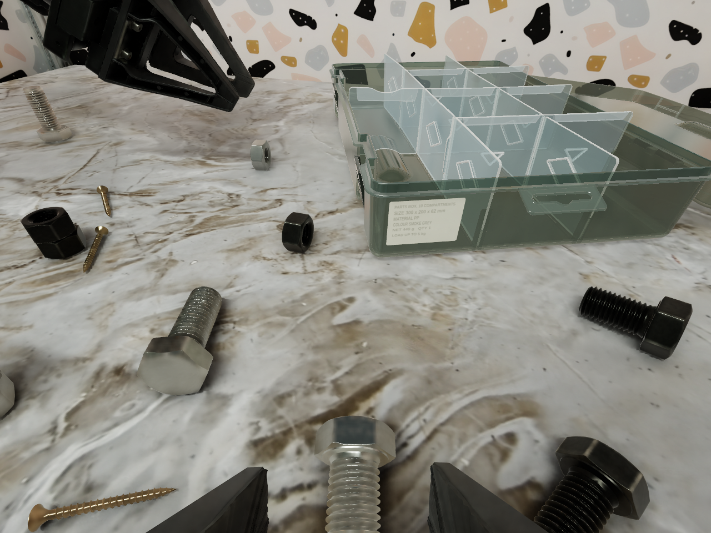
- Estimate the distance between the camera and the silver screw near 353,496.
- Estimated at 105 mm.
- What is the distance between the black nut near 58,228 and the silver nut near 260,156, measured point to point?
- approx 145 mm
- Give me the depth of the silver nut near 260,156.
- I'd estimate 300 mm.
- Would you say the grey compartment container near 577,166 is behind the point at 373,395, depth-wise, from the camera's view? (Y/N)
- Y
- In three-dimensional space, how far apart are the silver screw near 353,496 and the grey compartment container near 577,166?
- 216 mm or so.
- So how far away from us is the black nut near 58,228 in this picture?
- Estimated at 208 mm.
